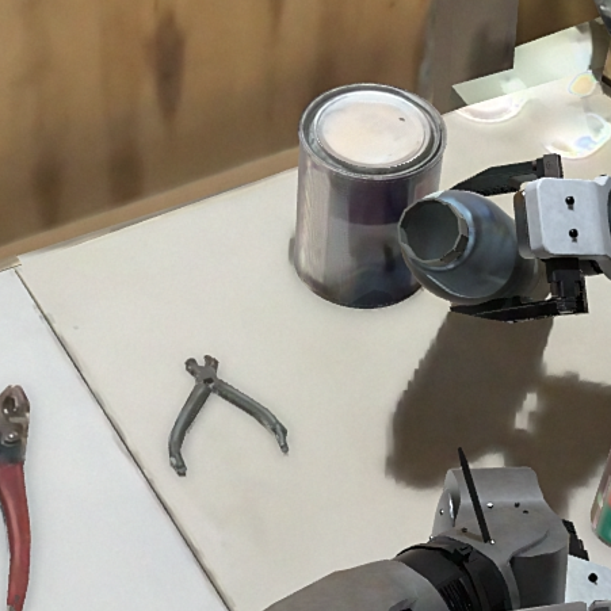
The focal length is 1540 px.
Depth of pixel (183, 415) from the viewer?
1096 millimeters
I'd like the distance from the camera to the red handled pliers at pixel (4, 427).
1081 millimeters
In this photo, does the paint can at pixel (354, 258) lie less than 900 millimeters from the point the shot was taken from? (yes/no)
No
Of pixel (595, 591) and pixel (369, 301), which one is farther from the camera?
Pixel (369, 301)
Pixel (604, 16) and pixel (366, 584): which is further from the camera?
Pixel (604, 16)
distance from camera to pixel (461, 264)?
950 millimeters
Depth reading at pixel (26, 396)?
1103 millimeters
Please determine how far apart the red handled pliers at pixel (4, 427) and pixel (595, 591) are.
436 millimeters
